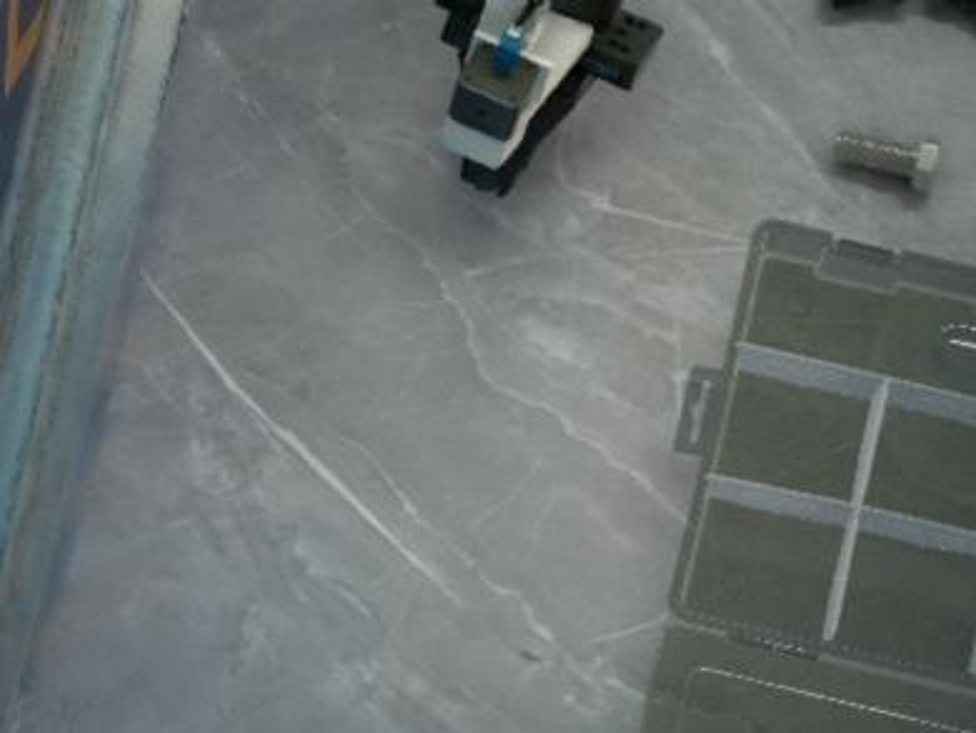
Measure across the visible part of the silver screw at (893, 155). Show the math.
Physical span ≈ 5.1 cm
Edges: (838, 142), (938, 167)
Span in pixels = √((938 - 838)² + (167 - 142)²) = 103 px
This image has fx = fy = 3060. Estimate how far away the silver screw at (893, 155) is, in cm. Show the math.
Depth = focal length × physical span / span in pixels = 3060 × 5.1 / 103 = 151.5 cm
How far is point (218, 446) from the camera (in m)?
1.514
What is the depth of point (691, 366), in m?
1.514
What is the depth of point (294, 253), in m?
1.530
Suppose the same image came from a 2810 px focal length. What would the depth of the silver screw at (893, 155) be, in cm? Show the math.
Depth = focal length × physical span / span in pixels = 2810 × 5.1 / 103 = 139.1 cm
